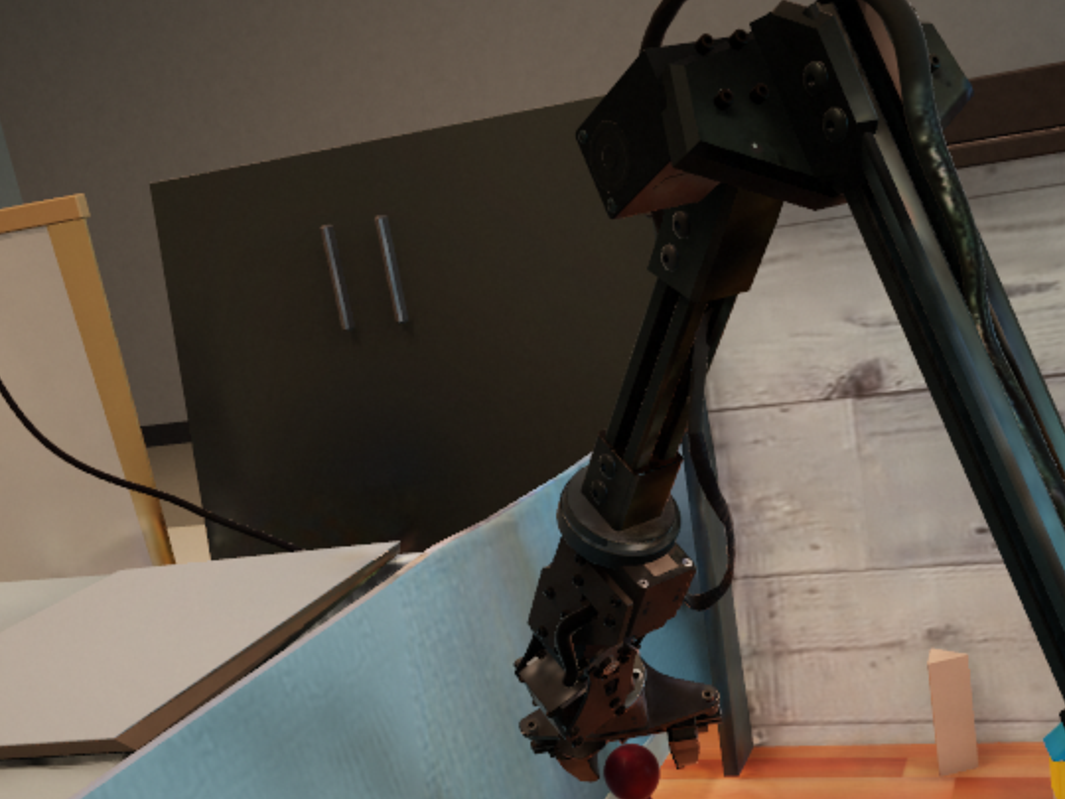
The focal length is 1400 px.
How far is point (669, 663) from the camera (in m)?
1.17
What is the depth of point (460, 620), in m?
0.88
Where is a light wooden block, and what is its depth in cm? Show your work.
Pixel: (955, 719)
Opposite edges: (946, 651), (959, 771)
Size in pixels = √((959 − 946)² + (771 − 651)²) = 121 px
Physical size ≈ 7.6 cm
Depth = focal length × physical size / size in pixels = 1400 × 7.6 / 121 = 87.9 cm
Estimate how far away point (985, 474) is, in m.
0.38
